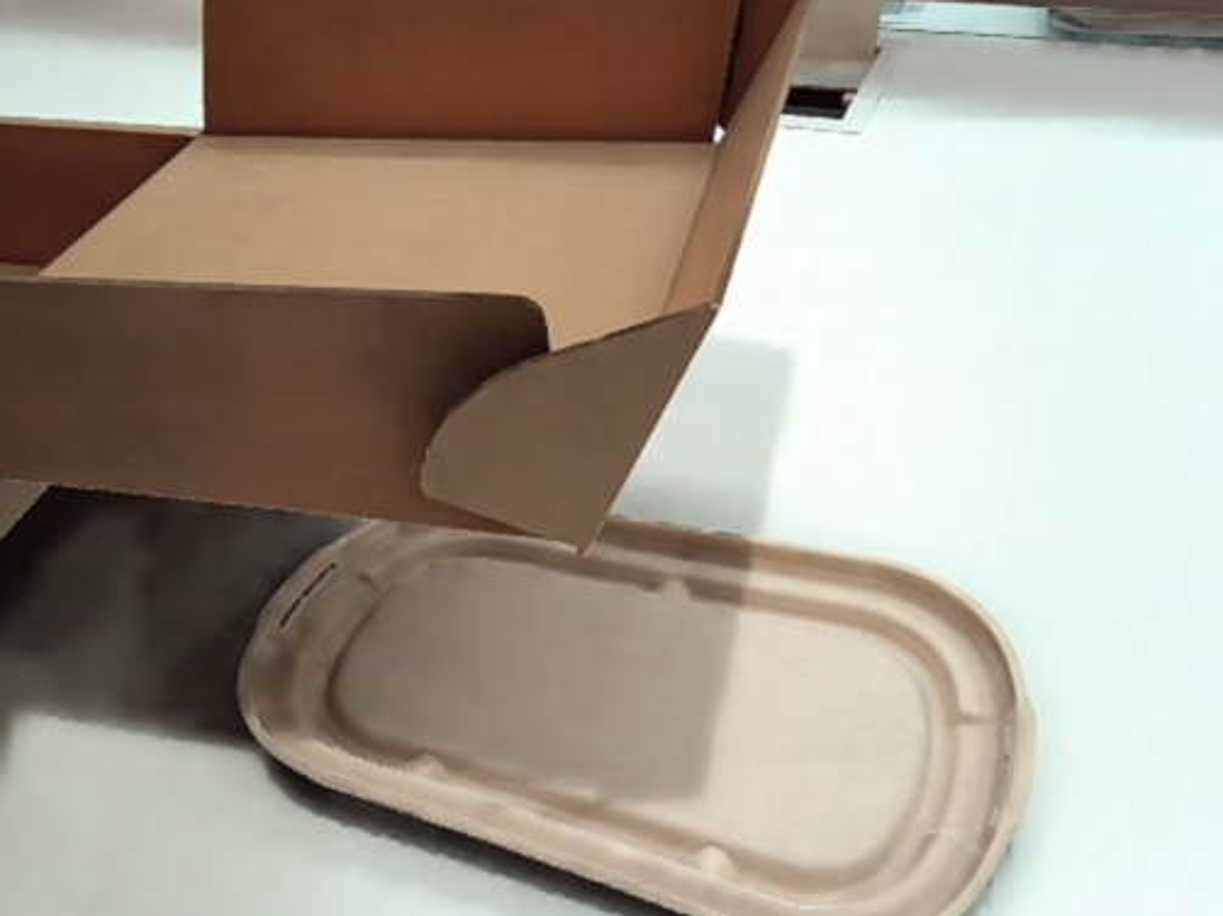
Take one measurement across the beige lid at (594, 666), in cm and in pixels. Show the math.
Physical size ≈ 20.5 cm
Edges: (304, 561), (1022, 822)
Size in the image = √((1022 - 304)² + (822 - 561)²) = 764 px
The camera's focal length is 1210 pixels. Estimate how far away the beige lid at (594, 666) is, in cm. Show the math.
Distance = focal length · physical size / size in the image = 1210 · 20.5 / 764 = 32.5 cm
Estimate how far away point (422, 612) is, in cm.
35.1
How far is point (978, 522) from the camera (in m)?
0.375
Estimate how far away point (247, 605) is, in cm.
37.4
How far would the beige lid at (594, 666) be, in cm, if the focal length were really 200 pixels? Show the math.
Distance = focal length · physical size / size in the image = 200 · 20.5 / 764 = 5.4 cm
